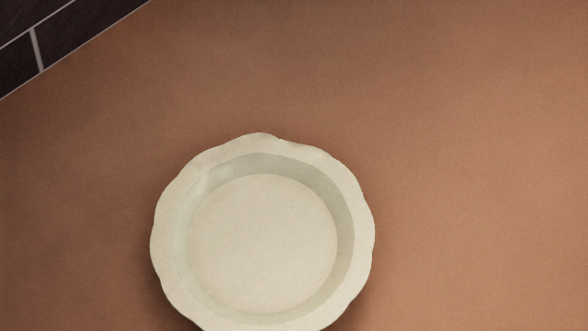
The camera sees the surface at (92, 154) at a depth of 105.0 centimetres.
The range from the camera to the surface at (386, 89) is 106.2 centimetres.
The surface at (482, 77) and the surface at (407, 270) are 9.9 centimetres apart.
